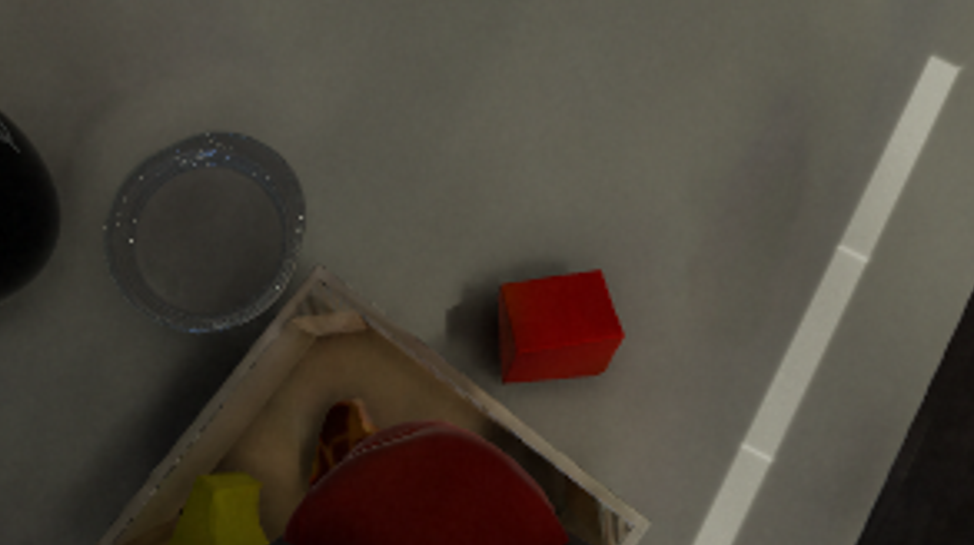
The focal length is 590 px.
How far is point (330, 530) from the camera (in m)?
0.09
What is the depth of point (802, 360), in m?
0.25
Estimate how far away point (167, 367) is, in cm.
25.2
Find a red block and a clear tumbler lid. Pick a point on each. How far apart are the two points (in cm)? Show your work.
Red block: at (576, 343), depth ≈ 21.2 cm
Clear tumbler lid: at (217, 220), depth ≈ 24.9 cm
Difference in the image plane ≈ 14.9 cm
Depth difference = 24.9 - 21.2 = 3.7 cm
Distance = √(difference in the image plane² + depth difference²) = √(14.9² + 3.7²) = 15.4 cm
